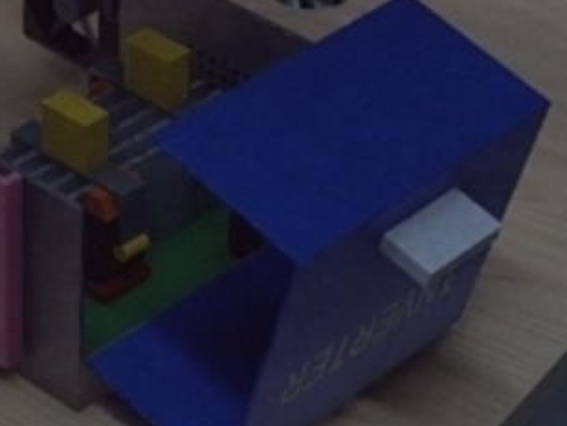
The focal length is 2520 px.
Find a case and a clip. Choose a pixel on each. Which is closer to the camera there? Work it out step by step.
Case: at (377, 228), depth ≈ 93.4 cm
Clip: at (77, 142), depth ≈ 104.1 cm
Depths: 93.4 < 104.1
Closer: case
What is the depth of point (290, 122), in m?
0.953
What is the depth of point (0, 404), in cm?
103.0
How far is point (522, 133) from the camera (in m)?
0.990
